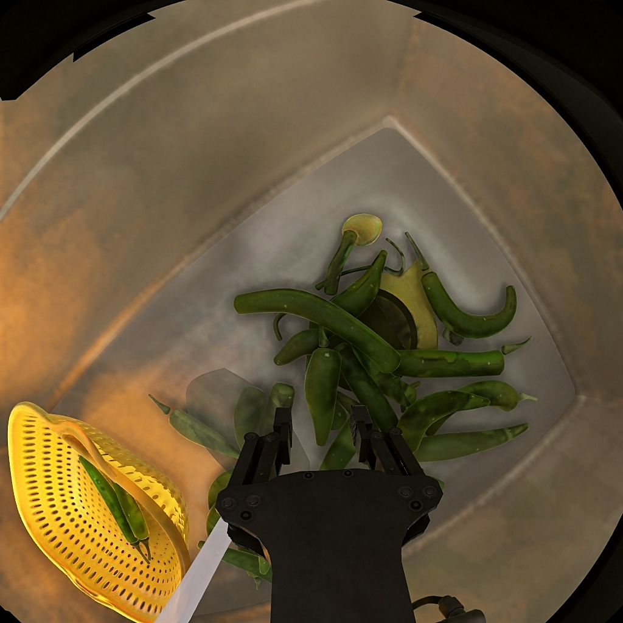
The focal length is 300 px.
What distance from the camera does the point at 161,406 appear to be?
0.224 m

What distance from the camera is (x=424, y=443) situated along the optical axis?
202 millimetres

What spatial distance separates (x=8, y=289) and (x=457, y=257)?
319mm

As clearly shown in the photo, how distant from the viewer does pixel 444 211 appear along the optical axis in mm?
220

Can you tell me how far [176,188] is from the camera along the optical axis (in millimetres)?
160

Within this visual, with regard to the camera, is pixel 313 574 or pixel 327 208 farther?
pixel 327 208

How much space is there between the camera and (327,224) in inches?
8.97

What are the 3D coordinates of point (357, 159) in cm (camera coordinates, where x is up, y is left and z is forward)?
(13.0, -3.9, 22.7)

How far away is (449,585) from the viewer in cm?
13.9

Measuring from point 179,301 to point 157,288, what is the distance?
0.085 ft

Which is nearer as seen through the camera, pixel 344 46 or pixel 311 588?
pixel 311 588

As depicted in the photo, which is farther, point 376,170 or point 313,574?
point 376,170

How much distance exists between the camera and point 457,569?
0.491 ft

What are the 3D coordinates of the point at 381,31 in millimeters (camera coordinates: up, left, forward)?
(180, -45, 125)

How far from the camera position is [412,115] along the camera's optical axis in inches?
8.07

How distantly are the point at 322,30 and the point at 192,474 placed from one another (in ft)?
1.147

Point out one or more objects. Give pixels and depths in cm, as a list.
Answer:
- hooked green pepper [471, 328]: 20.2 cm
- yellow-green rounded disc [369, 229]: 21.9 cm
- yellow plastic basket [159, 504]: 16.7 cm
- straight green pepper [412, 362]: 21.0 cm
- long green pepper [328, 313]: 19.8 cm
- little green pepper [309, 337]: 20.2 cm

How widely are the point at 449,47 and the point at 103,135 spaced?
0.208 m
